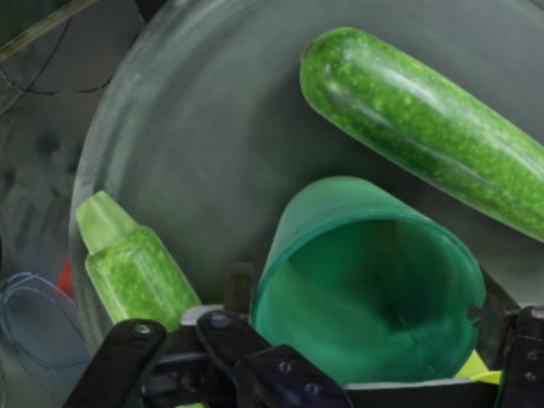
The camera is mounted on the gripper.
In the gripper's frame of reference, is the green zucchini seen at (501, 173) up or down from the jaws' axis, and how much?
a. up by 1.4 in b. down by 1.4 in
a. up by 1.4 in

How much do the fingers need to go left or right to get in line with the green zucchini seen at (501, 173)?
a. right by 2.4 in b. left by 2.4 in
a. right by 2.4 in

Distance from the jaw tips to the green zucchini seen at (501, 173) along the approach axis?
0.7 in

